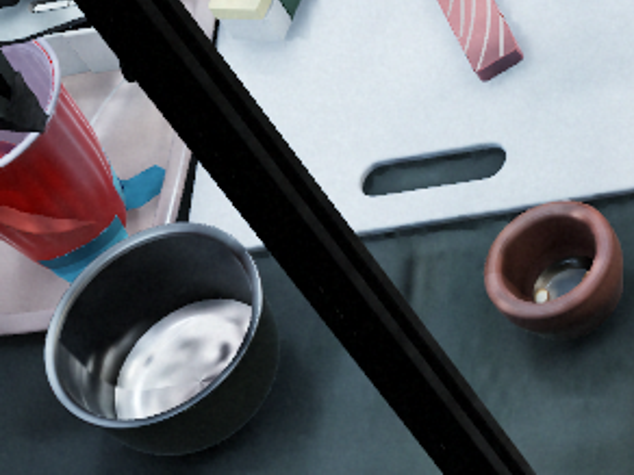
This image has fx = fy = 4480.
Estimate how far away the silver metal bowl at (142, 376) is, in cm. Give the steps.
Real span: about 11.8 cm
Opposite edges: (47, 383), (270, 305)
Span in pixels = sqrt((270 - 47)^2 + (383 - 305)^2) = 236 px
Depth = focal length * real span / span in pixels = 4480 * 11.8 / 236 = 224.0 cm
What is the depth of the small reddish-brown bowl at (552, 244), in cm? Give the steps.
Real span: about 6.9 cm
Opposite edges: (508, 320), (607, 221)
Span in pixels = sqrt((607 - 508)^2 + (320 - 221)^2) = 140 px
Depth = focal length * real span / span in pixels = 4480 * 6.9 / 140 = 220.8 cm
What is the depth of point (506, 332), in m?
2.230
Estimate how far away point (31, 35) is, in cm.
199.6
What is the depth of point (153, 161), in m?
2.381
